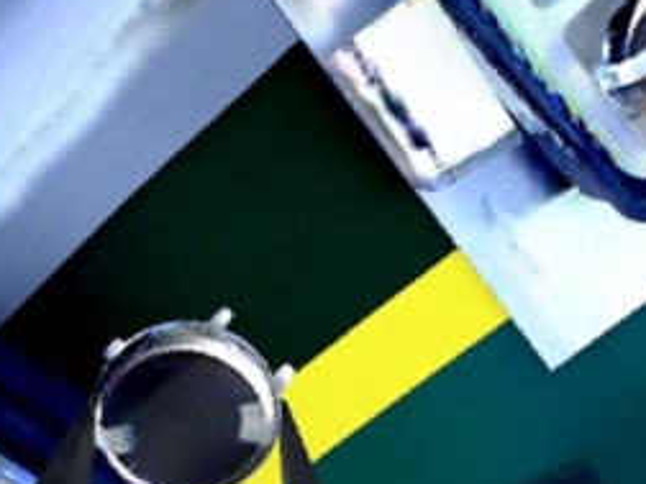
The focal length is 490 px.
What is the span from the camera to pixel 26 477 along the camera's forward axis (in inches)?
5.53

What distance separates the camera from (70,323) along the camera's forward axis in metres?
0.182

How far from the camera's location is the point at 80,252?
17.9 cm

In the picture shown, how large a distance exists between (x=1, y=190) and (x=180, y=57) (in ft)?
0.276

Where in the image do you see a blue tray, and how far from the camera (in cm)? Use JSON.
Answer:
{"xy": [14, 431], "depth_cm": 14.0}

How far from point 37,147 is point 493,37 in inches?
6.21

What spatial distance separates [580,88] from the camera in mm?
178

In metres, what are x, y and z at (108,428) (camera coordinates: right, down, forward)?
(-0.051, 0.044, 0.103)

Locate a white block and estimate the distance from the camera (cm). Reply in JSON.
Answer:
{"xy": [431, 116], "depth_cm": 17.0}

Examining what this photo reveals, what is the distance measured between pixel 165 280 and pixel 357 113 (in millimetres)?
98

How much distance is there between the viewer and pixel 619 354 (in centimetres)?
23.2

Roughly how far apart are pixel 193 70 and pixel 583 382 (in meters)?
0.206

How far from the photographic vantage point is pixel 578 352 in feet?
0.748

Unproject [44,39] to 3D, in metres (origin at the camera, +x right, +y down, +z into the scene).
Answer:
(-0.100, -0.072, 0.162)

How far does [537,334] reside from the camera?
22.0 cm

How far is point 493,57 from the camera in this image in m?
0.168
